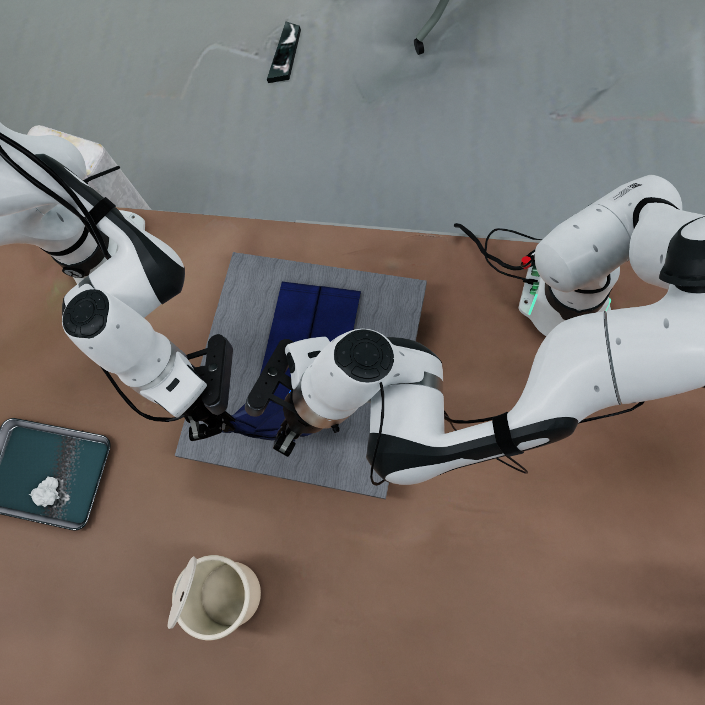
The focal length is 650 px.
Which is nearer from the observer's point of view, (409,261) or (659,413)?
(659,413)

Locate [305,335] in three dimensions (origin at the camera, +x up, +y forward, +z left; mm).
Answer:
(35, 1362, 97)

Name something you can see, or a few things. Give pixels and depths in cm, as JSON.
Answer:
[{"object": "cream bin", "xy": [221, 588], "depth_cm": 130.1}, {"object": "crumpled white paper", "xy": [43, 489], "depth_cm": 136.9}]

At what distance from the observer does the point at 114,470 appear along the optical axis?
4.611 ft

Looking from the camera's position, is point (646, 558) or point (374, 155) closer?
point (646, 558)

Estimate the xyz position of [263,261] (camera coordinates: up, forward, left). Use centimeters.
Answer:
(20.0, 143.8, 19.6)

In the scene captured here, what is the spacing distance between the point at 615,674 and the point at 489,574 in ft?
0.900

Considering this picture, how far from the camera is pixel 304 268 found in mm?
1422

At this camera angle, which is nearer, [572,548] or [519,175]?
[572,548]

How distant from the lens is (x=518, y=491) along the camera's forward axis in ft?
4.281

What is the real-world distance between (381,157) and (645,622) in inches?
71.63

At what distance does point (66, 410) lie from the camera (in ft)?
4.790

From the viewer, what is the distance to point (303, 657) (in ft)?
4.106

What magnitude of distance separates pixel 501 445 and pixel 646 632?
708 millimetres

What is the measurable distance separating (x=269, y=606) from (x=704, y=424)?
3.077ft

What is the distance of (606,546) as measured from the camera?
1.257 m

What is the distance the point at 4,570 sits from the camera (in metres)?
1.363

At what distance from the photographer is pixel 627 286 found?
1.414 metres
